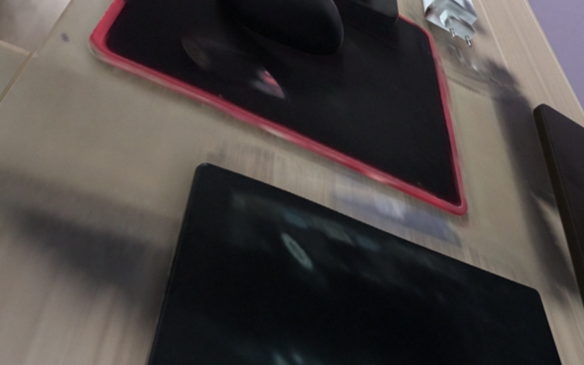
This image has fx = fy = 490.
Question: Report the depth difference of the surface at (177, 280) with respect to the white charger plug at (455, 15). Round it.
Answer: -10 in

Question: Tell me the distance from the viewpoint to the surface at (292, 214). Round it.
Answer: 9 in

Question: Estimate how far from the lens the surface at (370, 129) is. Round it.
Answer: 12 in

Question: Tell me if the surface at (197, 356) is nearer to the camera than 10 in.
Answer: yes

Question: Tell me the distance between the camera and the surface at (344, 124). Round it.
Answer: 12 in

